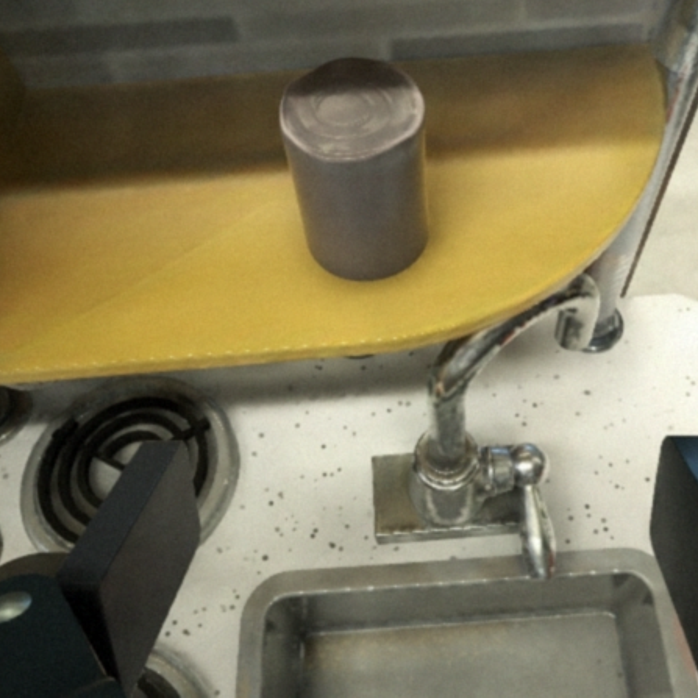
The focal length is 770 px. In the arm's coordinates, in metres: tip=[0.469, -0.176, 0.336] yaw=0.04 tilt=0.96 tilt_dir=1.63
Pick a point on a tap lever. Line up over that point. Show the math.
Tap lever: at (523, 470)
Spot straight below the gripper: (446, 684)
Offset right in the image ≈ 0.046 m
Offset up in the image ≈ 0.097 m
Image right, in the arm's axes = (cos(yaw), sin(yaw)) = (cos(0.04), sin(0.04)) = (0.999, 0.040)
Image up, in the arm's axes = (-sin(yaw), cos(yaw)) = (-0.040, 0.999)
Move = offset right × image right + offset up × image up = 0.046 × (0.999, 0.040) + 0.097 × (-0.040, 0.999) = (0.042, 0.099) m
Target = tip + move = (0.469, -0.176) + (0.042, 0.099) = (0.511, -0.077) m
Distance to move = √(0.042² + 0.099²) = 0.108 m
Lined up to begin with (within 0.02 m)? 0.108 ≥ 0.02, so no
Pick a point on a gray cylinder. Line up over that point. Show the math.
Gray cylinder: at (381, 122)
Spot straight below the gripper: (446, 684)
Offset right in the image ≈ -0.014 m
Offset up in the image ≈ 0.109 m
Image right, in the arm's axes = (cos(yaw), sin(yaw)) = (cos(0.04), sin(0.04)) = (0.999, 0.040)
Image up, in the arm's axes = (-sin(yaw), cos(yaw)) = (-0.040, 0.999)
Move = offset right × image right + offset up × image up = -0.014 × (0.999, 0.040) + 0.109 × (-0.040, 0.999) = (-0.018, 0.108) m
Target = tip + move = (0.469, -0.176) + (-0.018, 0.108) = (0.451, -0.068) m
Distance to move = √((-0.018)² + 0.108²) = 0.109 m
Lined up to begin with (within 0.02 m)? 0.109 ≥ 0.02, so no
